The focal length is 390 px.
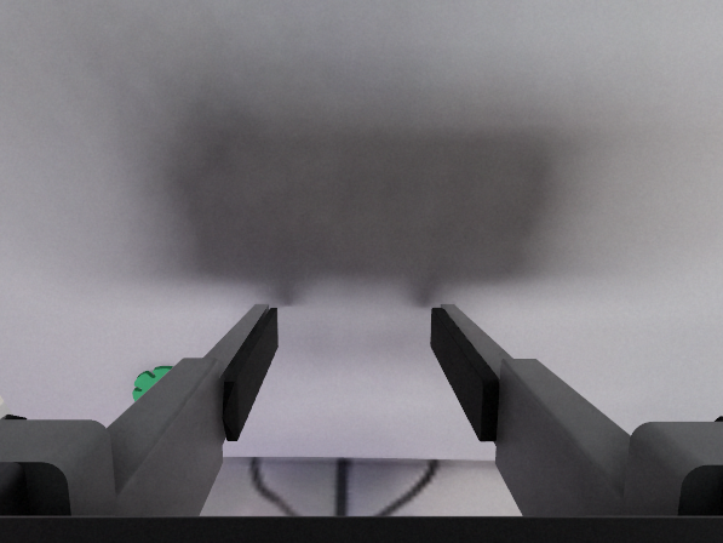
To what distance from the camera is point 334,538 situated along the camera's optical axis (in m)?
0.023

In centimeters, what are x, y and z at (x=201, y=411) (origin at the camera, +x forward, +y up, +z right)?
(6.4, -2.3, -2.6)

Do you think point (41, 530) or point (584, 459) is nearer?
point (41, 530)

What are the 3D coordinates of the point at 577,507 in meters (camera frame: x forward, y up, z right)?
(0.051, -0.029, 0.026)

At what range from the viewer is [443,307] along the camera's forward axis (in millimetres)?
116

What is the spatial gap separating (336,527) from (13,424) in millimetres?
35

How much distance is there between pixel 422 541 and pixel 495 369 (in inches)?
2.34

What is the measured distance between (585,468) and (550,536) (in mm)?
30

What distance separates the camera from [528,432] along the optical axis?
6.3cm

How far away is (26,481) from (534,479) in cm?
6.2

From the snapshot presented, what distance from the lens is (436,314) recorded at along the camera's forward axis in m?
0.111

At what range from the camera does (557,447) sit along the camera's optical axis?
5.5cm

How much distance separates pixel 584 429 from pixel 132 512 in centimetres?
5.5

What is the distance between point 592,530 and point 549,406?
0.036 meters

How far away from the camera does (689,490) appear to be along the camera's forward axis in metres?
0.035

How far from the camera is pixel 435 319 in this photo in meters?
0.113

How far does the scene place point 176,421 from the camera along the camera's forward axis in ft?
0.178

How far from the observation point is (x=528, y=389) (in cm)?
6.3

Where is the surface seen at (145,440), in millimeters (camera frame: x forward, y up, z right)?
(49, -21, -27)

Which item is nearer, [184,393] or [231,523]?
[231,523]

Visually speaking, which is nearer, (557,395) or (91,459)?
(91,459)
